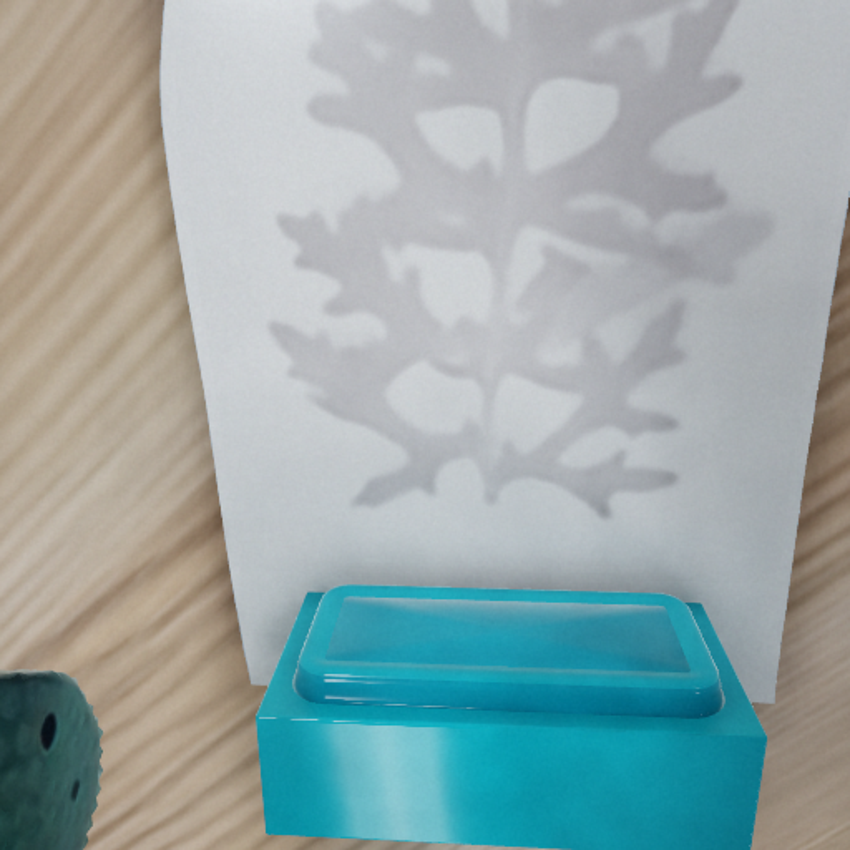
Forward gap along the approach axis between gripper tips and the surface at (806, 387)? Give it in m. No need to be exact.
0.02 m

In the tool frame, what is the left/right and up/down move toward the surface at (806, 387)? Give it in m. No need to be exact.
0.05 m to the right, 0.04 m up

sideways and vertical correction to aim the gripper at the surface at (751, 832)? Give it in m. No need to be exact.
0.03 m to the right, 0.02 m down

